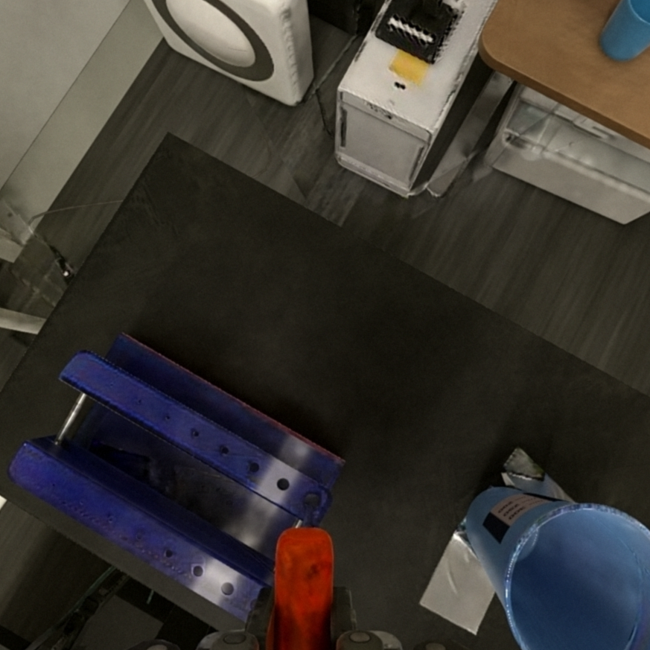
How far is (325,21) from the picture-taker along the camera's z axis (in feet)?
4.863

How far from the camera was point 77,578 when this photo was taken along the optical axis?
52.44 inches

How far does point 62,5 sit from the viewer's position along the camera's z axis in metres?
1.274

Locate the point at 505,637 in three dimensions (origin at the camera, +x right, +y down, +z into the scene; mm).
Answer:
(135, 234, 402)

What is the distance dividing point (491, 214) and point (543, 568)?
3.920ft

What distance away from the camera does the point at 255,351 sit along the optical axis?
16.64 inches

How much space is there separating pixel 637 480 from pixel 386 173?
106.5 cm

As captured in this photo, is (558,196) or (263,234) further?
(558,196)

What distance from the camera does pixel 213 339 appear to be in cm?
42.3

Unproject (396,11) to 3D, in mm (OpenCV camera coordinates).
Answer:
(146, -639, 1049)

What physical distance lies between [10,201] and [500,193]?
134.4cm

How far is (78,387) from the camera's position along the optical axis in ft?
1.105

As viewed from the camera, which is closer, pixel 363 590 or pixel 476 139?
pixel 363 590

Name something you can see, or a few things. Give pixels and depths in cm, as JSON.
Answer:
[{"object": "large blue cup", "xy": [585, 618], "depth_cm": 32.1}, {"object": "small blue cup", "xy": [628, 30], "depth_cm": 65.4}, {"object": "blue tool holder", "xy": [193, 453], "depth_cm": 33.3}]

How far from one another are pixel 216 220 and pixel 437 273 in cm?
105.9

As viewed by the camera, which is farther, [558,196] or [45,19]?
[558,196]

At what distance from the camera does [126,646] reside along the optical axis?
1131 millimetres

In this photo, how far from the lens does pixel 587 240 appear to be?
1.426 m
